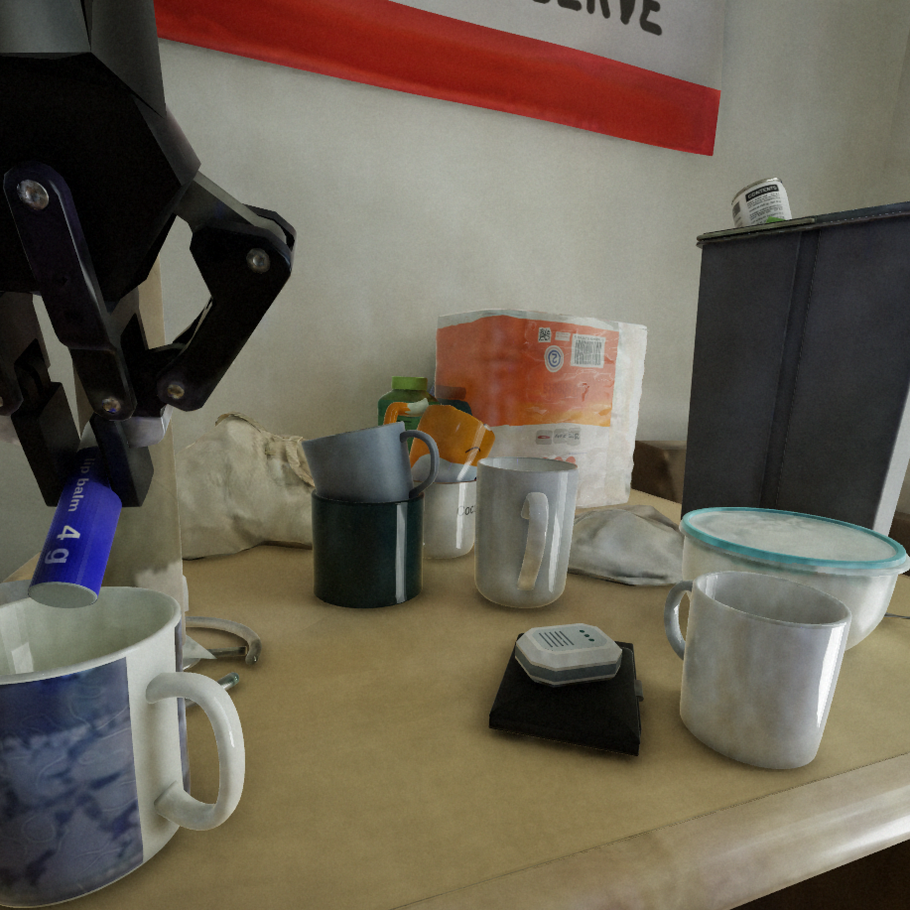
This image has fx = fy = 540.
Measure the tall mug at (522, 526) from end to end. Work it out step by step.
Physical size ≈ 14.3 cm
Opposite edges: (514, 607), (529, 457)
Apparent size = sqrt((529 - 514)^2 + (607 - 457)^2) = 151 px
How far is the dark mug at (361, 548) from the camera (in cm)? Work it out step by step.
Physical size ≈ 9.3 cm
Opposite edges: (312, 547), (422, 550)
Apparent size = sqrt((422 - 312)^2 + (550 - 547)^2) = 110 px
Depth = focal length * physical size / apparent size = 540 * 9.3 / 110 = 45.7 cm
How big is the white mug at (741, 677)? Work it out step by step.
Physical size ≈ 10.9 cm
Opposite edges: (722, 754), (767, 574)
Apparent size = sqrt((767 - 722)^2 + (754 - 574)^2) = 186 px
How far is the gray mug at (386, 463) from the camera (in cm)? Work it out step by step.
Physical size ≈ 10.6 cm
Opposite edges: (312, 478), (438, 453)
Apparent size = sqrt((438 - 312)^2 + (478 - 453)^2) = 128 px
Depth = focal length * physical size / apparent size = 540 * 10.6 / 128 = 44.7 cm
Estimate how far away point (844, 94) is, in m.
1.234
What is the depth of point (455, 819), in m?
0.238
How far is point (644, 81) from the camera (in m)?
1.060
